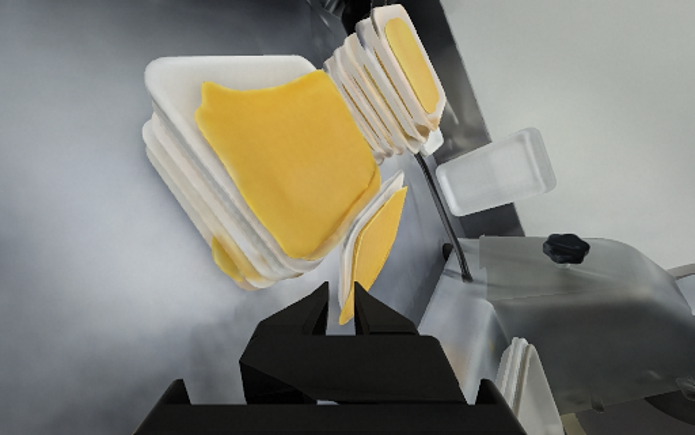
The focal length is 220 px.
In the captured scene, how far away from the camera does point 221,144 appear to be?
108 millimetres

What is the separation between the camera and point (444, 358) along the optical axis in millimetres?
71

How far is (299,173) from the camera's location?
0.148m

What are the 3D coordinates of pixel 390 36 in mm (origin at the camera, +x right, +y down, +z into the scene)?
(42, -179, 214)

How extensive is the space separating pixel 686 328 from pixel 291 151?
1.293 ft

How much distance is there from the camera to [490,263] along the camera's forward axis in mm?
342

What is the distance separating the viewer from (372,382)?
65mm

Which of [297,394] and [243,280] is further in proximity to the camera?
[243,280]

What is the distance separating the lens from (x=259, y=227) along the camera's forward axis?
0.374 ft

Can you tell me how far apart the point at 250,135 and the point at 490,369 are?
0.310 metres

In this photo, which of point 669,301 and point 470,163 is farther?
point 470,163

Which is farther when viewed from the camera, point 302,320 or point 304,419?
point 302,320

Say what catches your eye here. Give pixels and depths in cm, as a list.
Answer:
- white tray (517, 154): 46.1 cm
- cheese tray (382, 239): 26.8 cm

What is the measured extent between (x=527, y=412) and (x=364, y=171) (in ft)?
0.959

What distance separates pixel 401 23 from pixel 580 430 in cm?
54.6

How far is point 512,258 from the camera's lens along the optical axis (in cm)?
33.0

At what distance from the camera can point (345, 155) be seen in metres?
0.185

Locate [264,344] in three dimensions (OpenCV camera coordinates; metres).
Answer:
(-0.029, 0.045, 0.076)
